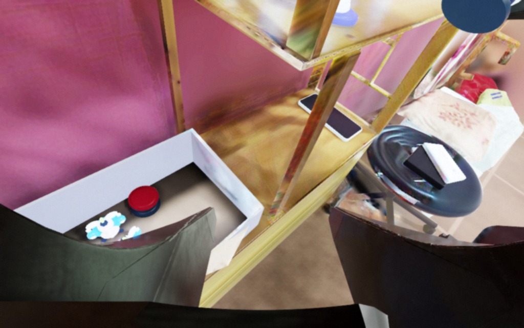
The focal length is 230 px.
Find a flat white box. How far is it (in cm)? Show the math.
Pixel: (447, 164)
Endpoints: (428, 142), (456, 181)
Size in pixels = √((456 − 428)² + (181 − 142)²) = 48 px
Physical size ≈ 14.6 cm
Depth = focal length × physical size ÷ size in pixels = 230 × 14.6 ÷ 48 = 70.0 cm
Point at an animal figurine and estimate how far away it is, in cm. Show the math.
Pixel: (112, 221)
Endpoints: (101, 217), (112, 238)
Size in pixels = √((112 − 101)² + (238 − 217)²) = 24 px
Physical size ≈ 3.4 cm
Depth = focal length × physical size ÷ size in pixels = 230 × 3.4 ÷ 24 = 32.6 cm
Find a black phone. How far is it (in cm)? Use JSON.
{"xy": [348, 126], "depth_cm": 60.6}
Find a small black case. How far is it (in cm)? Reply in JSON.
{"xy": [419, 157], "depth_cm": 72.0}
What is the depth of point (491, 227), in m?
0.328
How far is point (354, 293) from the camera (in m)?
0.104
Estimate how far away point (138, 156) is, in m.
0.348
